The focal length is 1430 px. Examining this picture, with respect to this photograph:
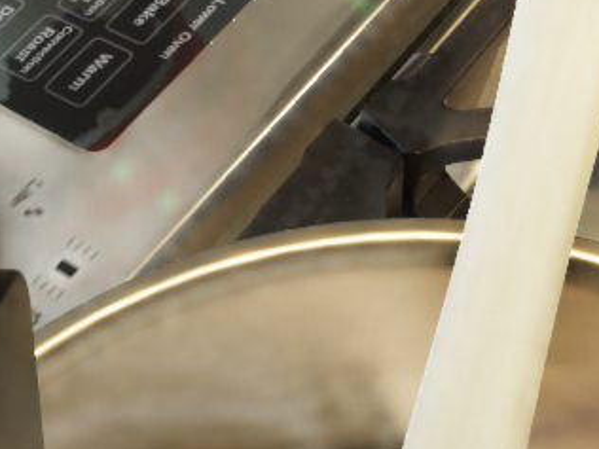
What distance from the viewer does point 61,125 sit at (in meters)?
0.351

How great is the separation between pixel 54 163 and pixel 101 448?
0.439ft

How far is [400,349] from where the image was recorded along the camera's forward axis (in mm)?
219

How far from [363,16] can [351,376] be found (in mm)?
134

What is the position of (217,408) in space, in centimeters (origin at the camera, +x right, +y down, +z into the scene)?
(-1.3, 3.0, 22.8)

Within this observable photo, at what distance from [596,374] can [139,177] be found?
0.473 ft

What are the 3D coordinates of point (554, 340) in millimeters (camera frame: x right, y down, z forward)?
(37, 17, 208)

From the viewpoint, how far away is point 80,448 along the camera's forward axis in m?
0.210

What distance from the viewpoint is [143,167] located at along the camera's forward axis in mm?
329

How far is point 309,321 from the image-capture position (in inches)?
8.07

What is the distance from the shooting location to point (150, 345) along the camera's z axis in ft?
0.633

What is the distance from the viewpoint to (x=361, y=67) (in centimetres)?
35.3

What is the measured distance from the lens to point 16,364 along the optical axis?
10.5 centimetres

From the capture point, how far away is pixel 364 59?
1.156ft

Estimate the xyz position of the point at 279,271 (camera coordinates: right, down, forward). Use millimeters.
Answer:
(-3, 6, 189)
